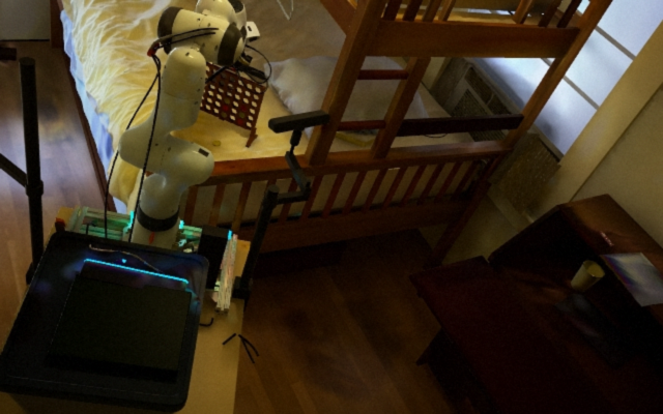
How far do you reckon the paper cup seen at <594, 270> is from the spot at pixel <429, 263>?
Roughly 1.06m.
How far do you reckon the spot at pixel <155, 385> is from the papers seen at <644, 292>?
Roughly 1.61m.
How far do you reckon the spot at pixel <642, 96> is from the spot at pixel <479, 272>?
Roughly 0.89m.
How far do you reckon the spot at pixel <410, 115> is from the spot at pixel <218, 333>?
Roughly 1.44m.
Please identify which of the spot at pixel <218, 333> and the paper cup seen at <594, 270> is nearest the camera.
The nearer one is the spot at pixel <218, 333>.
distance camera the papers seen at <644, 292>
Its depth is about 2.04m.
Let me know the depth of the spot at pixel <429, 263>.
Close to 3.29m.
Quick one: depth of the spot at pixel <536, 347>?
Depth: 2.09m.
